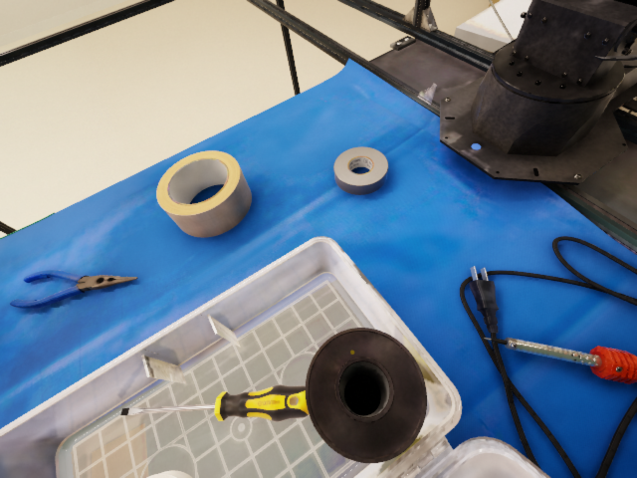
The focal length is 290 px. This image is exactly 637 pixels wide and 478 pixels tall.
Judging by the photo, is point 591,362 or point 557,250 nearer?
point 591,362

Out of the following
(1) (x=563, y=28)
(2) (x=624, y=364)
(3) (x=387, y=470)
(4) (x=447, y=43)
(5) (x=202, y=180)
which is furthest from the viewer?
(4) (x=447, y=43)

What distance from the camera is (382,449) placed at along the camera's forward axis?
0.572 feet

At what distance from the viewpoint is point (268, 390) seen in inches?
10.04

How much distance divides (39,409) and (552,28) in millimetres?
561

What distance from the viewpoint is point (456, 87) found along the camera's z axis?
1.604ft

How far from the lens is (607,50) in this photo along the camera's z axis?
10.29 inches

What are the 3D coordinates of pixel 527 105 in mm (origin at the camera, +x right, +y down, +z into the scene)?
(219, -140, 304)

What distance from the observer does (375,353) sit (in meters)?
0.20

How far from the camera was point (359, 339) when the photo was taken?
0.685 ft

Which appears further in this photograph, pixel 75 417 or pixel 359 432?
pixel 75 417

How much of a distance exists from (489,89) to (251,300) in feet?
1.16

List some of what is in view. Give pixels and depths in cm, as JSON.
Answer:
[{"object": "gray tape roll", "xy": [347, 181], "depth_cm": 38.1}, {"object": "blue-handled needle-nose pliers", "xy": [97, 282], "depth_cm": 36.0}, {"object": "wide tape roll", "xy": [192, 169], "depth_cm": 40.0}, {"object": "red soldering iron", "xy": [616, 368], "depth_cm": 23.4}]

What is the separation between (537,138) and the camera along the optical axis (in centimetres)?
32.5

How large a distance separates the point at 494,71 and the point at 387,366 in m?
0.34

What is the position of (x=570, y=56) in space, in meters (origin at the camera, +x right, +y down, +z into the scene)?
(0.249, -0.180, 0.286)

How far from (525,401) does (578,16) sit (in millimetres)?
349

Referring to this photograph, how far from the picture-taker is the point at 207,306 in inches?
9.73
